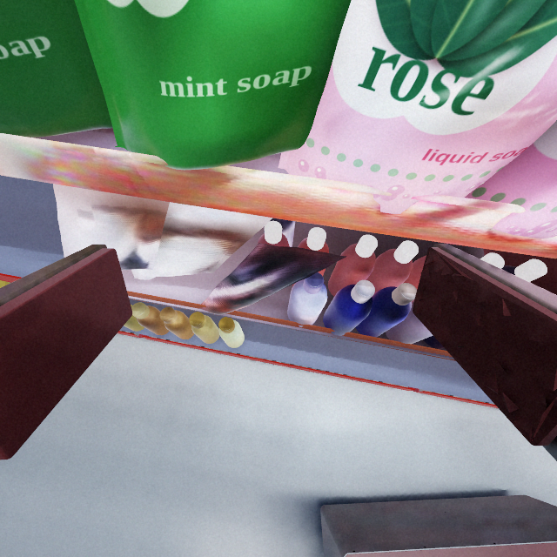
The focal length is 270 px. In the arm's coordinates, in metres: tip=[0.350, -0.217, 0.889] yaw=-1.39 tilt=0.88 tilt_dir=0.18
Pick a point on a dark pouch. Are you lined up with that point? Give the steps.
Dark pouch: pixel (277, 268)
Spot straight below the gripper: (272, 392)
Gap right in the image ≈ 0.008 m
Gap up in the image ≈ 0.132 m
Image right, in the arm's axes = (cos(yaw), sin(yaw)) = (cos(-1.39), sin(-1.39)) = (0.180, -0.984)
Image up, in the arm's axes = (-sin(yaw), cos(yaw)) = (0.984, 0.180)
Move = gap right * image right + gap up * image up = 0.008 * (0.180, -0.984) + 0.132 * (0.984, 0.180) = (0.131, 0.016) m
New position = tip + move = (0.350, -0.217) + (0.131, 0.016) = (0.481, -0.201) m
Length of the move = sqrt(0.131^2 + 0.016^2) = 0.132 m
Lined up (within 0.02 m)? 0.132 >= 0.02, so no
